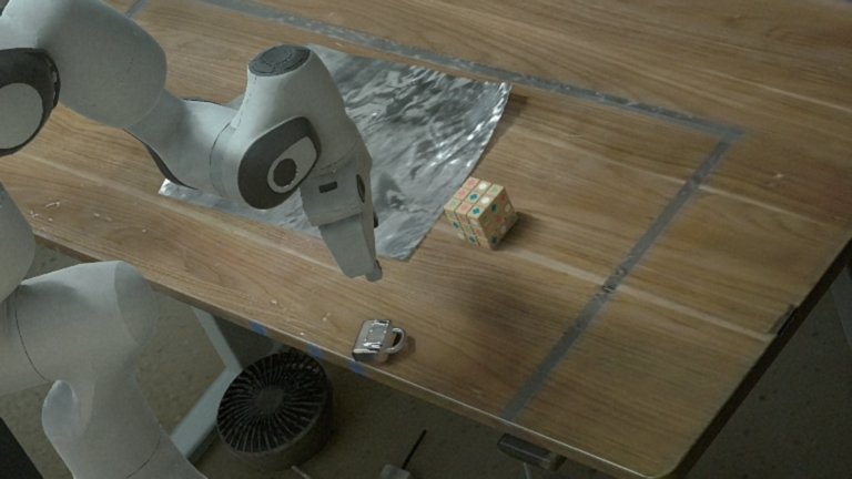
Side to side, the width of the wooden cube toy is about 0.08 meters.
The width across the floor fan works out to 0.21 meters.
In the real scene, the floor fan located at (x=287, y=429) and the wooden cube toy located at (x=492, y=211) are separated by 1.17 meters, point to point.
